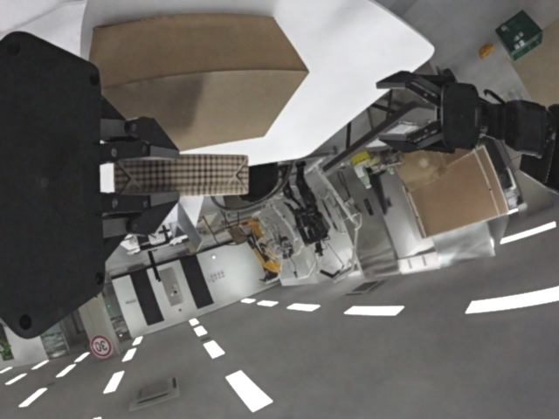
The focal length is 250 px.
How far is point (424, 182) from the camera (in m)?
1.517
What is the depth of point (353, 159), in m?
1.370
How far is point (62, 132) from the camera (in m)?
0.050
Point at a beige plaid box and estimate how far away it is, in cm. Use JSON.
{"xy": [208, 179], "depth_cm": 17.0}
